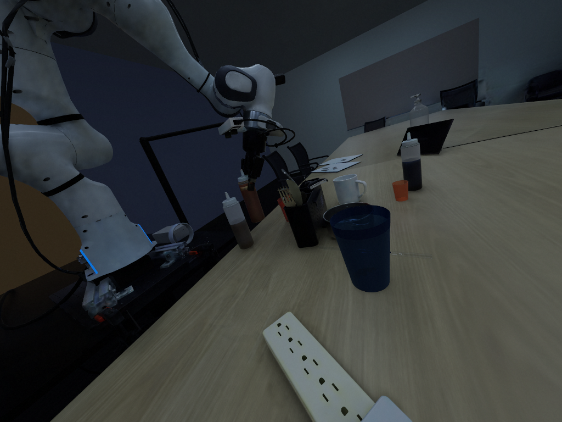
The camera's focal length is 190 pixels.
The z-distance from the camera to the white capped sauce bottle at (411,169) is 0.577 m.
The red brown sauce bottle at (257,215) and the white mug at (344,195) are 0.293 m apart.
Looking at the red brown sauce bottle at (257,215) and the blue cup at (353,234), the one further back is the red brown sauce bottle.
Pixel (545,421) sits 0.145 m from the camera.
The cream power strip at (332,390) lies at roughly 0.179 m from the camera.
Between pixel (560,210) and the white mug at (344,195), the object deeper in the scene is the white mug at (344,195).
